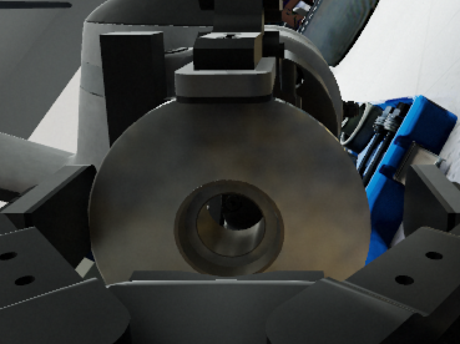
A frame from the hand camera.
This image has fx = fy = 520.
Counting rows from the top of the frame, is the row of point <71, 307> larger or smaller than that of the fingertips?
The row number is larger for point <71, 307>.

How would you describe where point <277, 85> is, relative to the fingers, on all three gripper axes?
The move is 0.7 centimetres to the right, 2.7 centimetres up and 2.2 centimetres forward.

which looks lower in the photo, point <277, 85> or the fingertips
The fingertips are lower in the photo.

